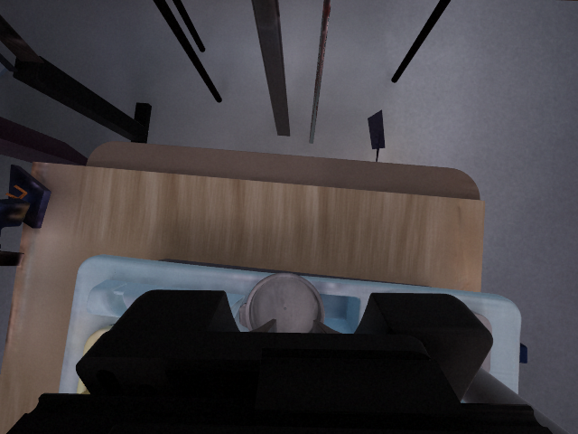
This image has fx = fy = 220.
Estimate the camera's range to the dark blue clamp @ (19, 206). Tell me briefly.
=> Roughly 26.6 cm.
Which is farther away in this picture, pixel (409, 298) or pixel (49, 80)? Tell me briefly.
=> Pixel (49, 80), I'd say.
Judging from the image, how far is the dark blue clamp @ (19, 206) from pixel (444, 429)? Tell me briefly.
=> About 41.8 cm apart.
